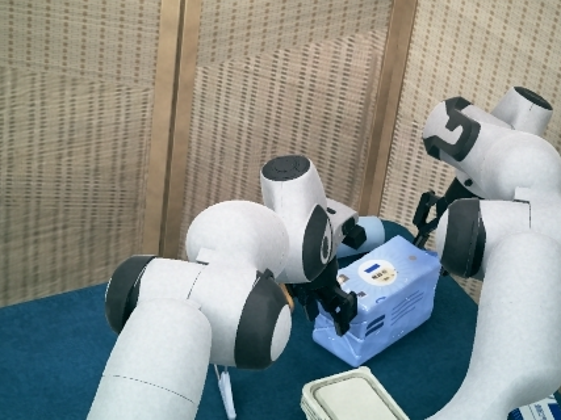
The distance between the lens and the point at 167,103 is 2.7 meters.
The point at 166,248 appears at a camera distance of 2.9 meters.
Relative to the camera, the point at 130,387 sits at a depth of 1.7 meters.
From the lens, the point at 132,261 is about 1.9 meters away.
